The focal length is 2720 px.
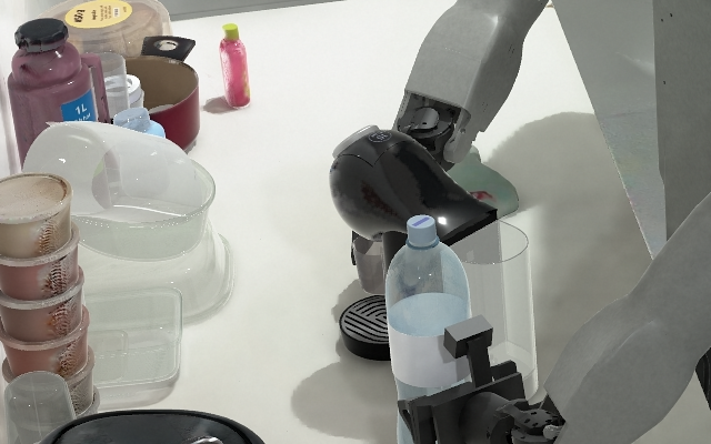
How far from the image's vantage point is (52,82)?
10.517 feet

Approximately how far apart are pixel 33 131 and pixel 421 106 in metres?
0.462

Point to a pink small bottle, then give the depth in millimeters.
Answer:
(240,81), 3546 millimeters

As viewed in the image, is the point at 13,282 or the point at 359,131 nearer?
the point at 13,282

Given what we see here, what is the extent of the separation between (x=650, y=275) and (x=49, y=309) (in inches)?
23.59

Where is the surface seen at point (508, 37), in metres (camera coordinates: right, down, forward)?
(0.179, -0.217, 3.191)

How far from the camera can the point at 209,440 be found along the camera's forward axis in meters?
2.321

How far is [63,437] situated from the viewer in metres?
2.348

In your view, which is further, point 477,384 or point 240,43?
point 240,43

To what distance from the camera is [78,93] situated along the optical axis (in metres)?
3.221

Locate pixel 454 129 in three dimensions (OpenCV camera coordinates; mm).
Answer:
(116, -108, 3165)

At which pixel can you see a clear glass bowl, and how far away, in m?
(139, 236), 3.073 m

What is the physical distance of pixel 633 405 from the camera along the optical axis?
8.322ft

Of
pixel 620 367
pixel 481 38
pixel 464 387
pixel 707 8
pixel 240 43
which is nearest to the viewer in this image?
pixel 620 367

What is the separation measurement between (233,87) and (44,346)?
0.905m

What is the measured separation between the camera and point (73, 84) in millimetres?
3214

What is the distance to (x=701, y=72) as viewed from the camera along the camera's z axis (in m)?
2.955

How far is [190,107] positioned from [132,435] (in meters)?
1.146

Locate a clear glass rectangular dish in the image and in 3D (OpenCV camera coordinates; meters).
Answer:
(162, 322), at (-0.218, 0.114, 3.079)

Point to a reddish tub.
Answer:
(20, 276)

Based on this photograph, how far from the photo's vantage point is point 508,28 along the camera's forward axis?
3.190 m
